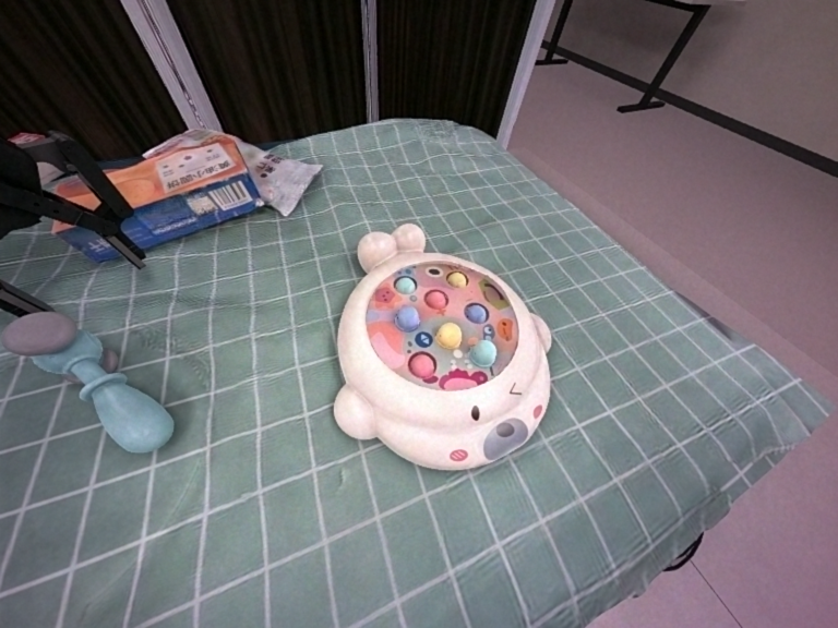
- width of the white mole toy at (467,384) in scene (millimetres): 196
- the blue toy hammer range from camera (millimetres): 203
